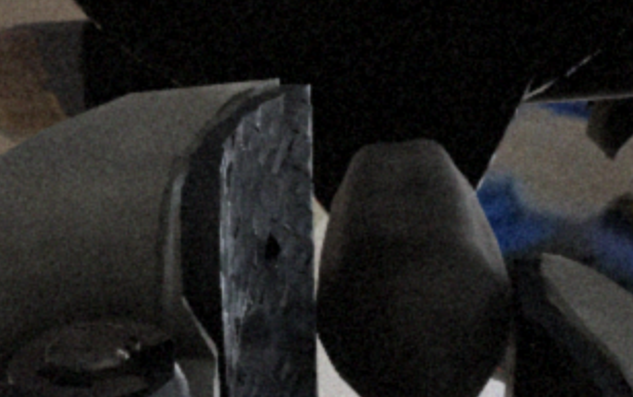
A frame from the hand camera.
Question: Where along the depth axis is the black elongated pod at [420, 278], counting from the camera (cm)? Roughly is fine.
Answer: 10 cm

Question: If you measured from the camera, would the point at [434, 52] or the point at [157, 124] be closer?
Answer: The point at [157, 124]

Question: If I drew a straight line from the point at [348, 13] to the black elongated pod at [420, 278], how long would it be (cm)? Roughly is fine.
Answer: 4 cm

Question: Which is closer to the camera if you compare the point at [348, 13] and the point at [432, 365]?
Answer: The point at [432, 365]

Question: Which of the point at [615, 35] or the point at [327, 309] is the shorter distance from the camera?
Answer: The point at [327, 309]

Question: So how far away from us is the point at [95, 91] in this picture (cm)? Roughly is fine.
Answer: 14 cm

